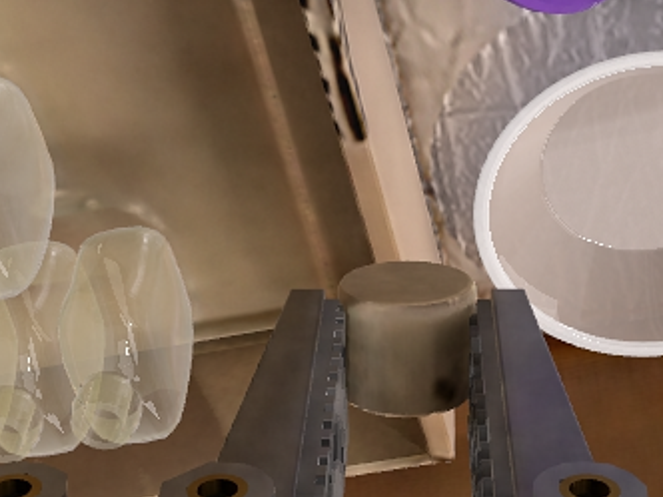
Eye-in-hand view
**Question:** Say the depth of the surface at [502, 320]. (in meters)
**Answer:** Looks like 0.194 meters.

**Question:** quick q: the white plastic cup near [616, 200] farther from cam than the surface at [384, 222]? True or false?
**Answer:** True

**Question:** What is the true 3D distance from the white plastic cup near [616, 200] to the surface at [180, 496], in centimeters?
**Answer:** Just about 17.5 centimeters.

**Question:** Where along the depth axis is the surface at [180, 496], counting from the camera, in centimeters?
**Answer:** Maybe 14.6 centimeters.

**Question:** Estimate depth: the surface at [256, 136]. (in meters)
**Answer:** Roughly 0.296 meters.

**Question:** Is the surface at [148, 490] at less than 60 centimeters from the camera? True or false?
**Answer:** True

